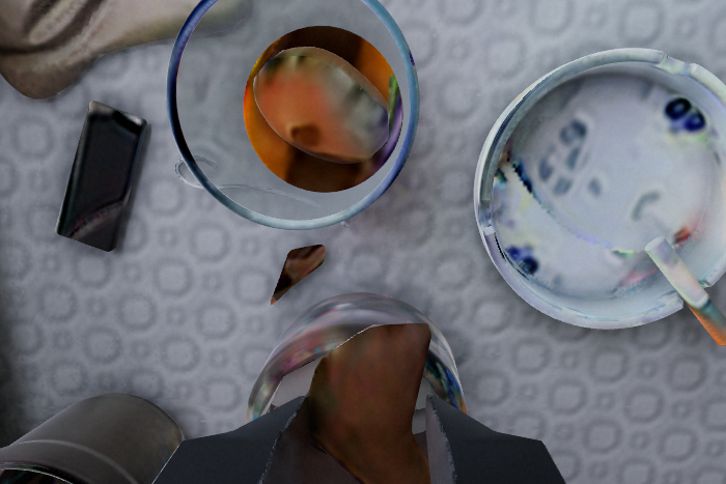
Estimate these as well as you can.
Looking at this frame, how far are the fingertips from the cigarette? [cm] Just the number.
15.3

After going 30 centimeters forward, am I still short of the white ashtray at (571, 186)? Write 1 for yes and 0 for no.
0

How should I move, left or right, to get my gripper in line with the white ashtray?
right

